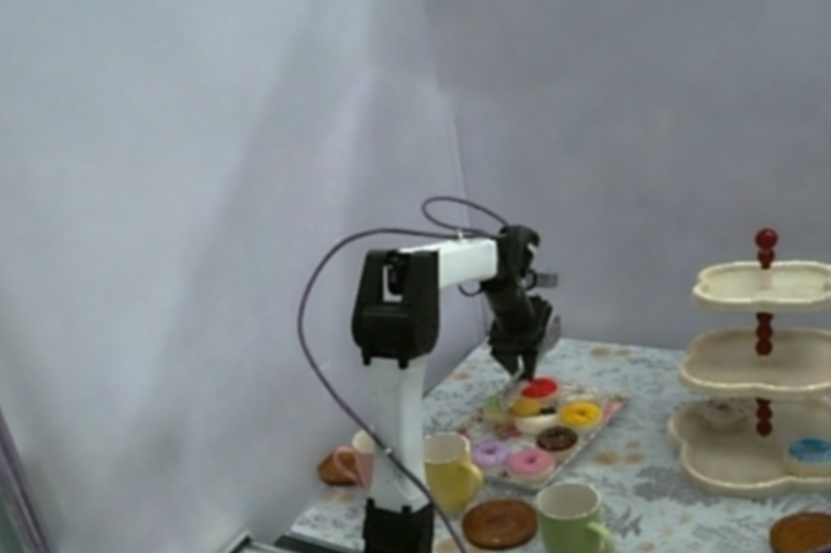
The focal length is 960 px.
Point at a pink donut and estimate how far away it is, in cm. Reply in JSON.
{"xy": [535, 467], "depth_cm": 143.4}
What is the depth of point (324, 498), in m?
1.54
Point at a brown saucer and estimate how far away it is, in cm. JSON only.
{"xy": [488, 518], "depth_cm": 139.1}
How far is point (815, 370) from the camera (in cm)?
132.1
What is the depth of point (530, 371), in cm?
147.6
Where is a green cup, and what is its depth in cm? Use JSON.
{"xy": [565, 532], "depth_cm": 121.2}
